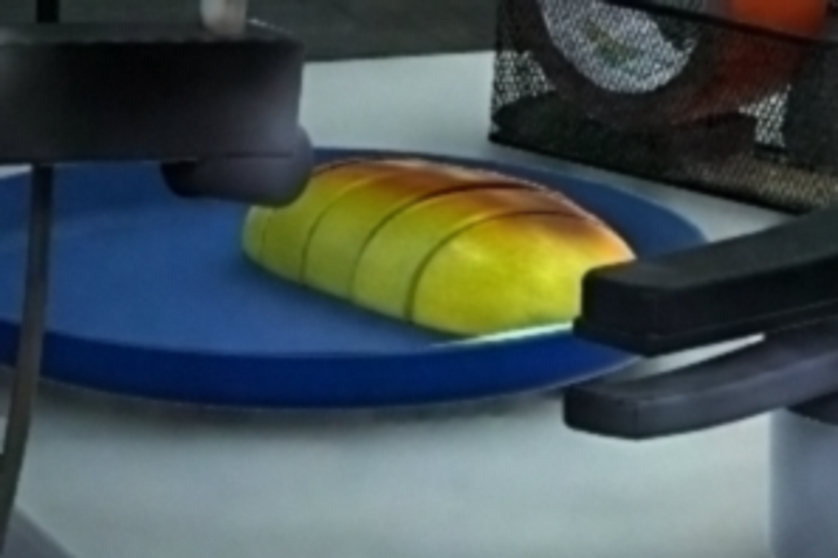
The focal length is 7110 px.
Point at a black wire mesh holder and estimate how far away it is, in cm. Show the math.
Pixel: (828, 46)
Edges: (713, 14), (713, 196)
Apparent size = 196 − 14 = 182 px
Actual size ≈ 6.1 cm
Depth = focal length × actual size ÷ apparent size = 7110 × 6.1 ÷ 182 = 238.3 cm
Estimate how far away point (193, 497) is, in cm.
199.1
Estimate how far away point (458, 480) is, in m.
2.019
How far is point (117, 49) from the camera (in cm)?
139.1
